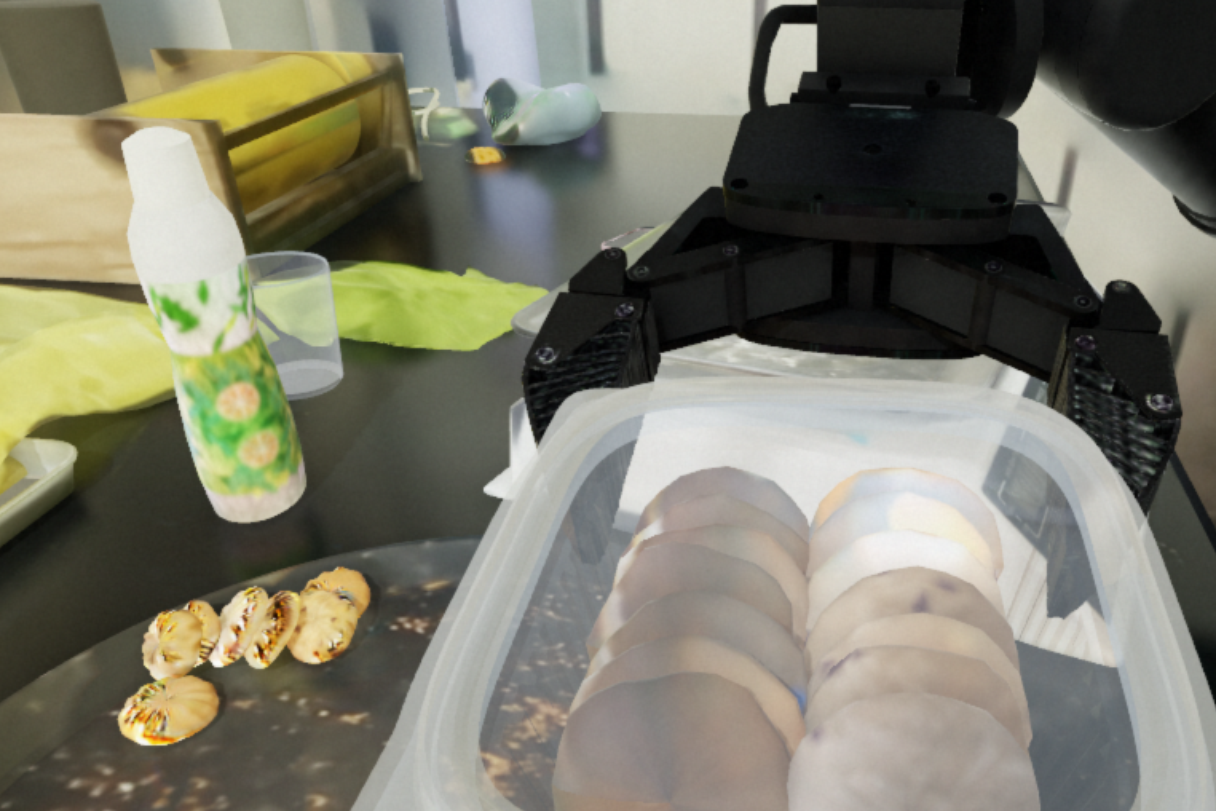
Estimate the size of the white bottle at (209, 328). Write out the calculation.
True size ≈ 16.9 cm
Endpoints: (175, 209), (264, 519)
Size in pixels = sqrt((264 - 175)^2 + (519 - 209)^2) = 323 px
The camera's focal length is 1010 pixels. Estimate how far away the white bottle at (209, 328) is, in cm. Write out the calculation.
Distance from the camera = focal length * true size / size in pixels = 1010 * 16.9 / 323 = 52.8 cm
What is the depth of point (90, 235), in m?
0.892
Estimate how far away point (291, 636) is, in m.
0.471
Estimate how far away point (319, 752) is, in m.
0.425
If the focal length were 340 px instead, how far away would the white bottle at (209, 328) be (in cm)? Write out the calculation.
Distance from the camera = focal length * true size / size in pixels = 340 * 16.9 / 323 = 17.8 cm
